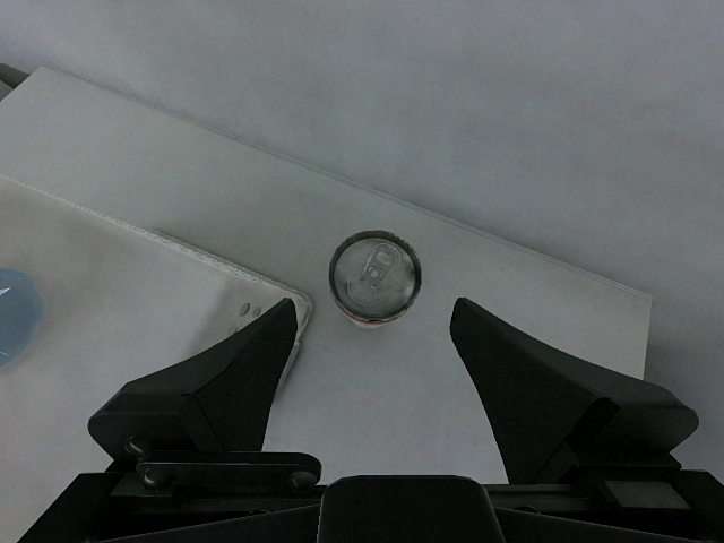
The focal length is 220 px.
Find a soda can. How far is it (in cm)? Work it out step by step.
Position in the image: (360, 278)
Endpoints: (340, 310), (408, 243)
Apparent span = √((408 − 340)² + (310 − 243)²) = 95 px
True span ≈ 5.7 cm
Distance from the camera = focal length × true span ÷ apparent span = 220 × 5.7 ÷ 95 = 13.2 cm
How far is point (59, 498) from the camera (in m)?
0.047
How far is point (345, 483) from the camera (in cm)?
2.6
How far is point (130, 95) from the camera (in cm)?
35.8
